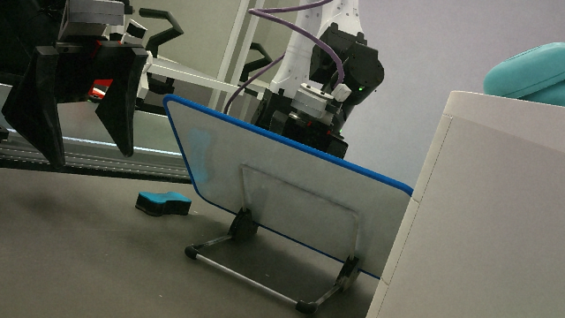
Give the depth of the blue bone-shaped whiteboard eraser at (161, 206) relative to the camera. Tell me briefly. The blue bone-shaped whiteboard eraser at (161, 206) sits about 755 mm away.
Estimate the real-world distance between the blue bone-shaped whiteboard eraser at (161, 206) and pixel (404, 316). Tell me briefly. ~353 mm
Depth reading at pixel (114, 63)? Tell me briefly. Around 690 mm.
Tell me how far into the scene pixel (488, 164) sits, measured from the camera. Tell me briefly. About 488 mm from the camera.
